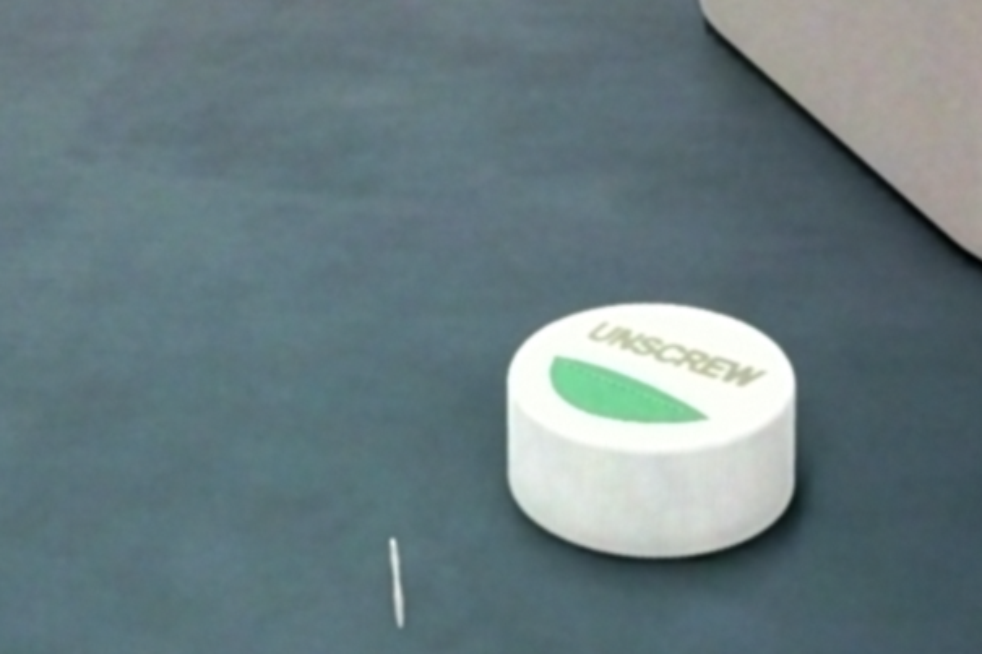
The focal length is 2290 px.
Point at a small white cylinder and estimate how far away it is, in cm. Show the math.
Position in the image: (583, 406)
Edge pixels: (508, 430), (793, 430)
Span in the image = 793 - 508 = 285 px
Physical span: about 3.0 cm
Depth = focal length * physical span / span in the image = 2290 * 3.0 / 285 = 24.1 cm
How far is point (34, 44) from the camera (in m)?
0.385
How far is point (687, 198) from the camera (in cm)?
31.3
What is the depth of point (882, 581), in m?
0.234
